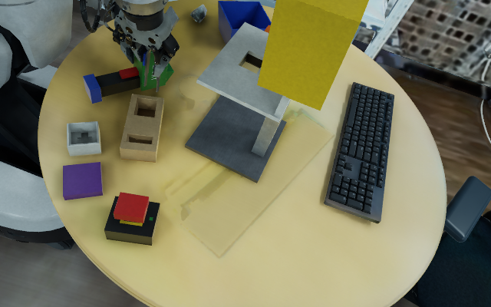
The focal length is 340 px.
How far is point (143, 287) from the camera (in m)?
0.573
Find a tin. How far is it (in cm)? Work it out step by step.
Location: (78, 140)
Edges: (82, 122), (84, 154)
Size in the image = √((84 − 82)² + (154 − 122)²) = 32 px
Actual size ≈ 6.7 cm
Depth = focal length × actual size ÷ size in the image = 340 × 6.7 ÷ 32 = 71.2 cm
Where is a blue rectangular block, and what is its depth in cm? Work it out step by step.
Location: (92, 87)
Edges: (89, 74), (96, 102)
Size in the image = √((96 − 89)² + (102 − 74)²) = 29 px
Actual size ≈ 6.0 cm
Depth = focal length × actual size ÷ size in the image = 340 × 6.0 ÷ 29 = 70.3 cm
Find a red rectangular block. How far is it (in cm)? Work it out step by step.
Location: (132, 208)
Edges: (115, 205), (147, 210)
Size in the image = √((147 − 115)² + (210 − 205)²) = 32 px
Actual size ≈ 5.0 cm
Depth = focal length × actual size ÷ size in the image = 340 × 5.0 ÷ 32 = 53.1 cm
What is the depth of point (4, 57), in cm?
75.1
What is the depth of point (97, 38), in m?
0.886
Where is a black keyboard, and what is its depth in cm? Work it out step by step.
Location: (364, 124)
Edges: (336, 146), (388, 158)
Size in the image = √((388 − 336)² + (158 − 146)²) = 53 px
Actual size ≈ 13.0 cm
Depth = focal length × actual size ÷ size in the image = 340 × 13.0 ÷ 53 = 83.4 cm
